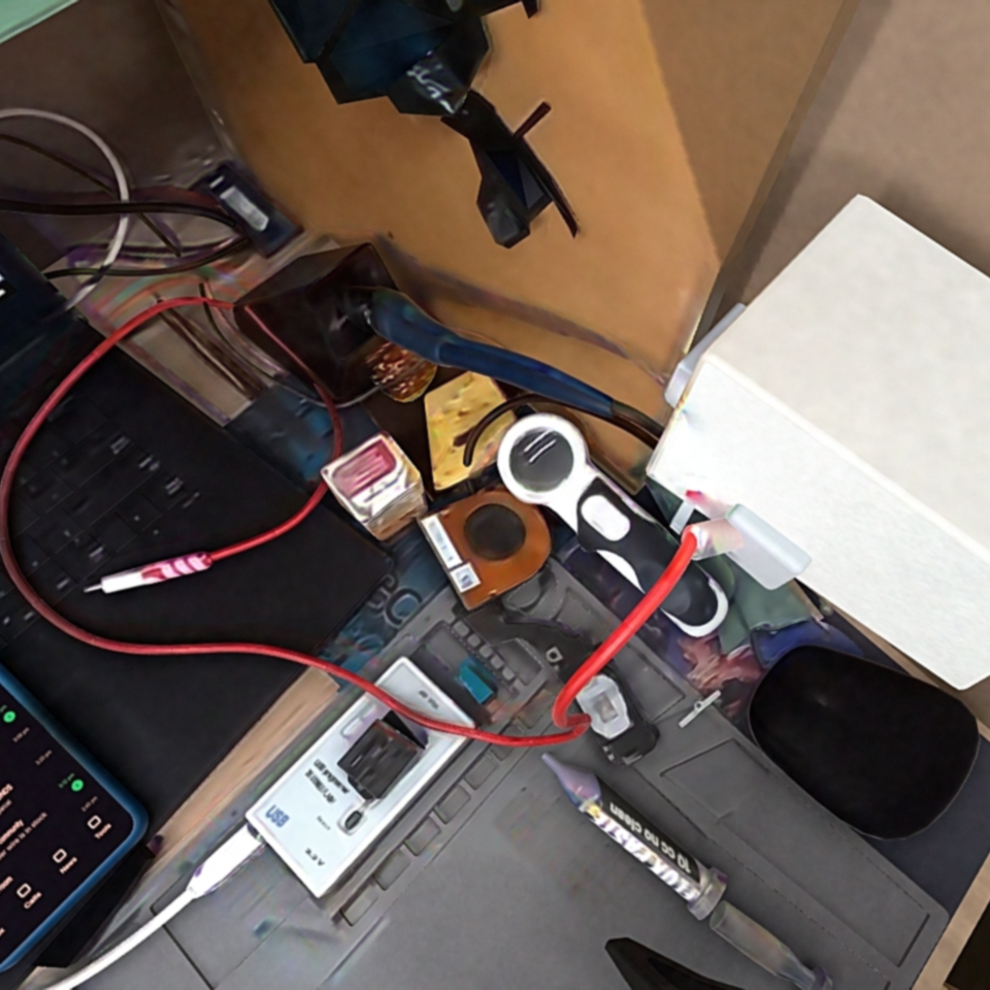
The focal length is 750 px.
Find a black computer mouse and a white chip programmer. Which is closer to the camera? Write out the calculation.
Black computer mouse: at (903, 749), depth: about 36.6 cm
White chip programmer: at (314, 812), depth: about 33.2 cm
Comparison: 33.2 < 36.6
Closer: white chip programmer
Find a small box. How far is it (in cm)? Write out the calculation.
Position in the image: (392, 497)
Edge pixels: (346, 509), (412, 463)
Size in pixels = sqrt((412 - 346)^2 + (509 - 463)^2) = 80 px
Actual size: about 3.8 cm
Depth = focal length * actual size / size in pixels = 750 * 3.8 / 80 = 35.6 cm
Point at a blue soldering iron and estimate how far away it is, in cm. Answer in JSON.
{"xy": [395, 315], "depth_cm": 34.1}
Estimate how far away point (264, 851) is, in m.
0.342
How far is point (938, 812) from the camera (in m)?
0.369
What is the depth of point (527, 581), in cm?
39.3
